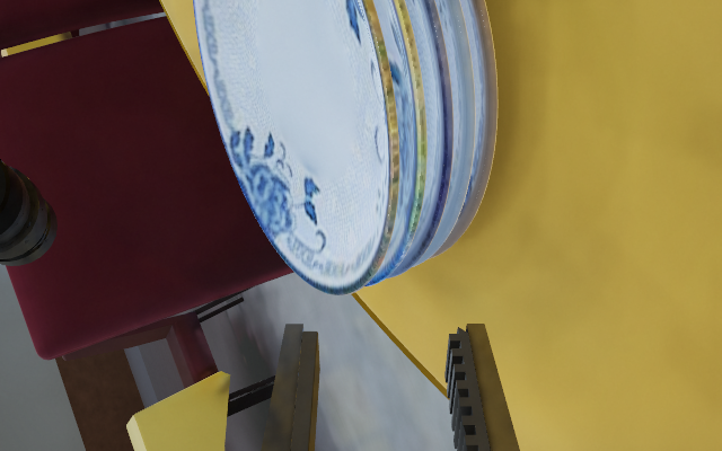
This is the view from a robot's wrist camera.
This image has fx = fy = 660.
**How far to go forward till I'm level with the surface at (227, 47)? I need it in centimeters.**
20.0 centimetres

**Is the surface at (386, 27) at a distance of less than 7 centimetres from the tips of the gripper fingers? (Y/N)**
N

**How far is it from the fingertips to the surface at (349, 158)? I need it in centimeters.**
11.7 centimetres

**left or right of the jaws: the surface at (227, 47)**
left

